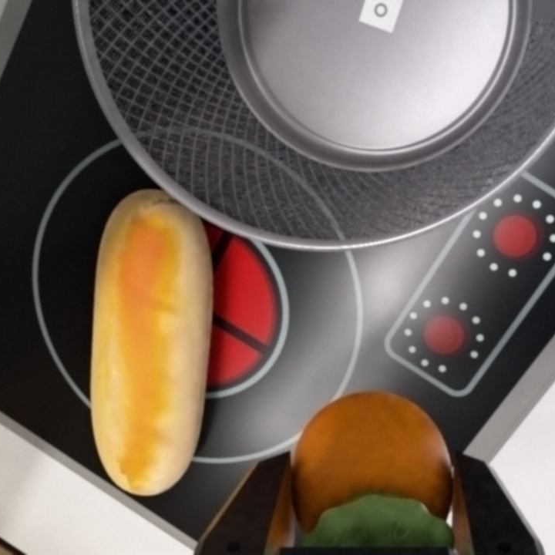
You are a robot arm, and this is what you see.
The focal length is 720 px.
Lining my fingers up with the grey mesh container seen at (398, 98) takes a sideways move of 0.7 cm to the right.
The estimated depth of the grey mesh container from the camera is 21.5 cm.
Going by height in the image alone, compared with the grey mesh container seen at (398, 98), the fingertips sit lower.
